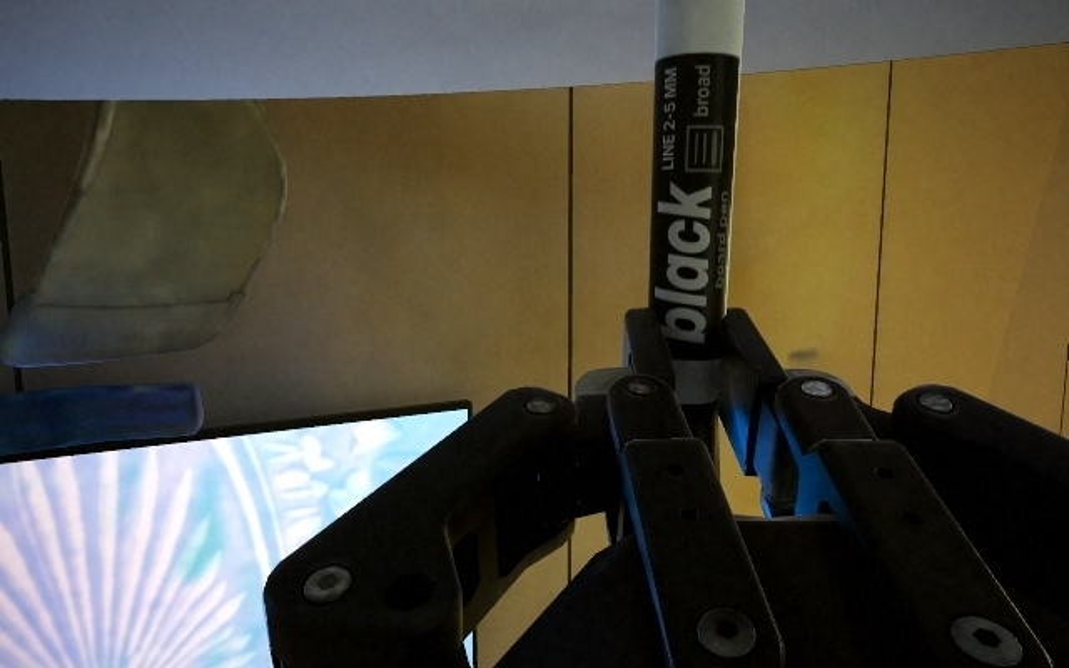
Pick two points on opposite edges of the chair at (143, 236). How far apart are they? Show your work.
Actual size ≈ 26.2 cm
Edge pixels: (65, 206), (251, 278)
Size in the image = √((251 − 65)² + (278 − 206)²) = 199 px
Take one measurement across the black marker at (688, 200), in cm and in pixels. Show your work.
Actual size ≈ 1.7 cm
Edge pixels: (651, 198), (733, 203)
Size in the image = √((733 − 651)² + (203 − 198)²) = 82 px
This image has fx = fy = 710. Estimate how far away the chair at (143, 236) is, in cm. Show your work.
Depth = focal length × actual size / size in the image = 710 × 26.2 / 199 = 93.5 cm
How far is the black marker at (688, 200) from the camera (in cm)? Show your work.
Depth = focal length × actual size / size in the image = 710 × 1.7 / 82 = 14.7 cm
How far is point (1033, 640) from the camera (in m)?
0.068
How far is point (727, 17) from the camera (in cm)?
14.3
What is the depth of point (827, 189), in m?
1.665
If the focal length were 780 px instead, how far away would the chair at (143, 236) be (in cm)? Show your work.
Depth = focal length × actual size / size in the image = 780 × 26.2 / 199 = 102.7 cm
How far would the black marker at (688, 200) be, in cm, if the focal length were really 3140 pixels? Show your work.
Depth = focal length × actual size / size in the image = 3140 × 1.7 / 82 = 65.1 cm
